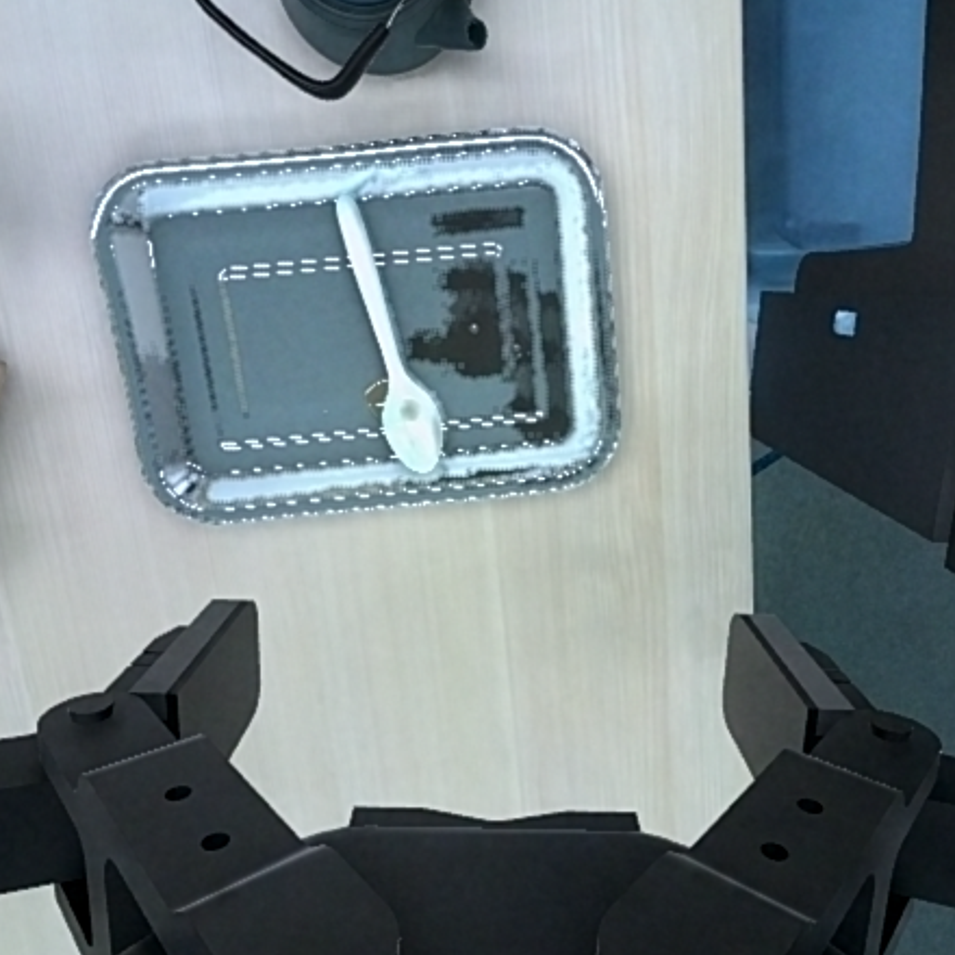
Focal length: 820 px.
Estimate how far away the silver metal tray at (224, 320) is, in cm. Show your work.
Real size ≈ 25.6 cm
Opposite edges: (115, 349), (611, 303)
Size in the image = √((611 − 115)² + (349 − 303)²) = 498 px
Distance from the camera = focal length × real size ÷ size in the image = 820 × 25.6 ÷ 498 = 42.2 cm
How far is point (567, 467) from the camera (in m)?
0.443
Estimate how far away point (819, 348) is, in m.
0.647
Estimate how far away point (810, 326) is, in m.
0.666
